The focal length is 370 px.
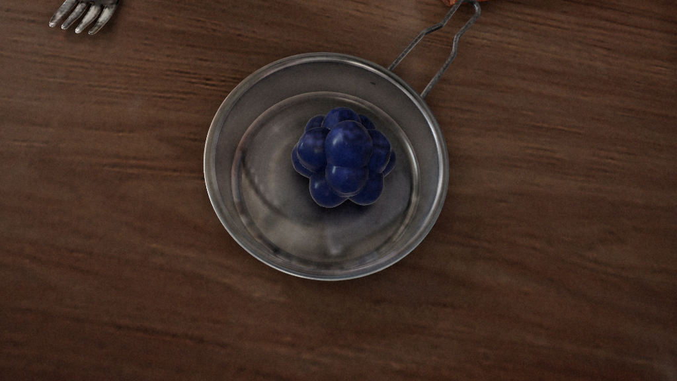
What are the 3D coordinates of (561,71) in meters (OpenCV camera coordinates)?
(0.128, -0.068, 0.212)

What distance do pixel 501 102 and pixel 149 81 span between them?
7.26 inches

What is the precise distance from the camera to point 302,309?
16.1cm

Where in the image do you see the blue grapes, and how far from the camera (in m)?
[335, 147], 0.144 m

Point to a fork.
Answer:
(98, 5)

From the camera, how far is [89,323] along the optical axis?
0.496 ft

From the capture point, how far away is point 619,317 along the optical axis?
17.2 centimetres

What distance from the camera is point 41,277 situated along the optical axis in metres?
0.15

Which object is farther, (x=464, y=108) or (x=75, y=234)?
(x=464, y=108)

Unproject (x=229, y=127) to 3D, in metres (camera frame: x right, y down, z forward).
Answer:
(-0.047, -0.027, 0.159)

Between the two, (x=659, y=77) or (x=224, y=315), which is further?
(x=659, y=77)

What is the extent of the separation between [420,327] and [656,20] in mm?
241

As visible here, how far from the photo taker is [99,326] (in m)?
0.15

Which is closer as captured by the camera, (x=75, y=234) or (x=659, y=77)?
(x=75, y=234)

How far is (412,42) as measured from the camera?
0.585ft

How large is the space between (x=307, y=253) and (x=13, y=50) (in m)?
0.18

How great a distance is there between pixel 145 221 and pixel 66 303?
0.144 ft

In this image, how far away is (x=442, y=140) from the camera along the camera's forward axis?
15.7 cm

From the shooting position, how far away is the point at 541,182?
0.19m
